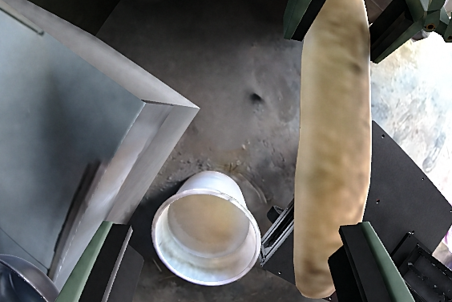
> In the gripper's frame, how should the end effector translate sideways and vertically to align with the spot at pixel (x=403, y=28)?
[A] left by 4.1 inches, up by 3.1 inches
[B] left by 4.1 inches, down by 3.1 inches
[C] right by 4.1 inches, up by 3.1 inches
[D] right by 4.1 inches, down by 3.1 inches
C
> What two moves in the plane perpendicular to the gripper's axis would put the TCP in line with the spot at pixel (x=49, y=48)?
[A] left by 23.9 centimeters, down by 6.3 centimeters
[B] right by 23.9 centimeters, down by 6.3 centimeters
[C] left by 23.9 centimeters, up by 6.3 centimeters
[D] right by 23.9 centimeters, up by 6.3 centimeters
C
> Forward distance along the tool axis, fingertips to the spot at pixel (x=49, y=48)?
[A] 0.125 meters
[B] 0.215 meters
B
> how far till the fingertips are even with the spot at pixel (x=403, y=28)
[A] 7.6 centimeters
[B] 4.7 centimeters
A
